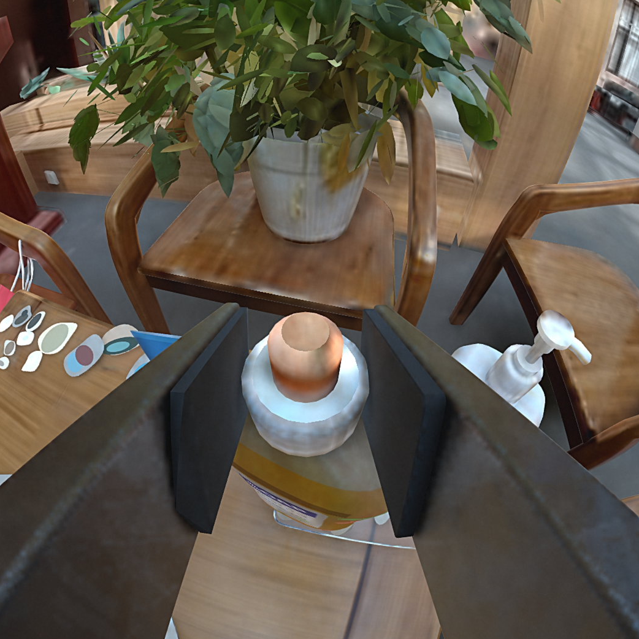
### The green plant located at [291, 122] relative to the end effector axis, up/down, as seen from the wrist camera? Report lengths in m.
up 0.191m

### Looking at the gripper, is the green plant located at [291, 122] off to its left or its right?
left

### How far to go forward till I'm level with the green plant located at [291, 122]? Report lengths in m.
0.387m

